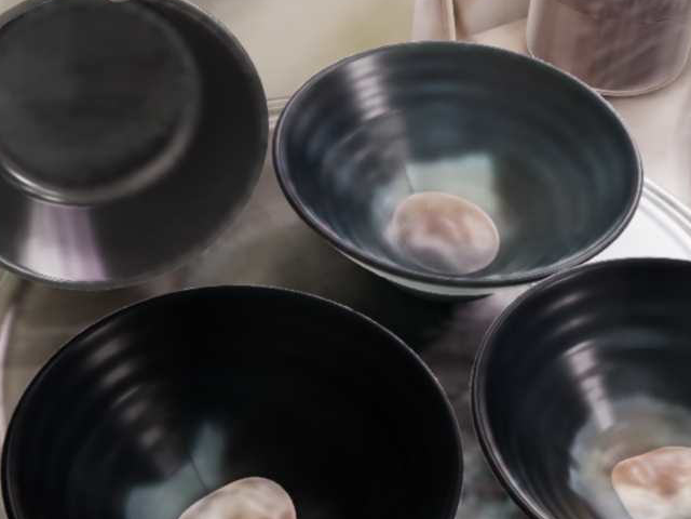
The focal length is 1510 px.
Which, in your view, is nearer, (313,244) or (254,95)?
(254,95)

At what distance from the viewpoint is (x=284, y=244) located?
803mm

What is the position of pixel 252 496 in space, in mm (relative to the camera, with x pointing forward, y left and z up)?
(667, 41, -104)

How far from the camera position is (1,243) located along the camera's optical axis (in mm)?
724

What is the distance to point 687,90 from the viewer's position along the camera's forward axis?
3.534 ft

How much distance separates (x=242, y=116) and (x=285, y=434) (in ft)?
0.521

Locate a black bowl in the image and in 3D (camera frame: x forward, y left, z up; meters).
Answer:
(216, 430), at (0.682, 0.058, -0.077)

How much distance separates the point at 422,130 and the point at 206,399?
22.0cm

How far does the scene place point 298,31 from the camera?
101.3cm

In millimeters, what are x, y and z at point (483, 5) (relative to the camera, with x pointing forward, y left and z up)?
(1097, -100, 184)

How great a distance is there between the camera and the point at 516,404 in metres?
0.671

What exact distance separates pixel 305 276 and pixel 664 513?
224 millimetres

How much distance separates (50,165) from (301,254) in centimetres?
13.8

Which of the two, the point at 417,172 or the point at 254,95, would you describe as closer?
the point at 254,95

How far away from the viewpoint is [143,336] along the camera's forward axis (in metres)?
0.672

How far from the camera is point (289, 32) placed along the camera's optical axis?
1.009 meters

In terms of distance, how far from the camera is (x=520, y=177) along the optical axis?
81.2 centimetres

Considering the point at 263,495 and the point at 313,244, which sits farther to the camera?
the point at 313,244
